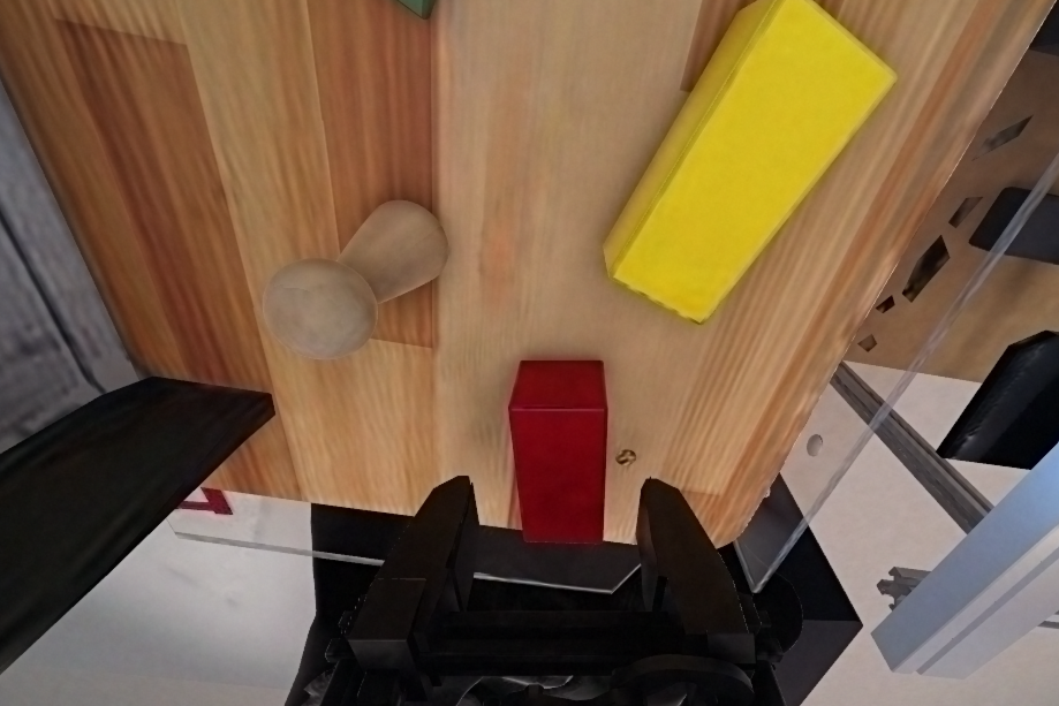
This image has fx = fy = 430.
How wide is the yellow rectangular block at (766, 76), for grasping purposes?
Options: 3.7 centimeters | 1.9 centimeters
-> 3.7 centimeters
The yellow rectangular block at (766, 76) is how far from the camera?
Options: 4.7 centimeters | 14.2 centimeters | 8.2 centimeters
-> 8.2 centimeters
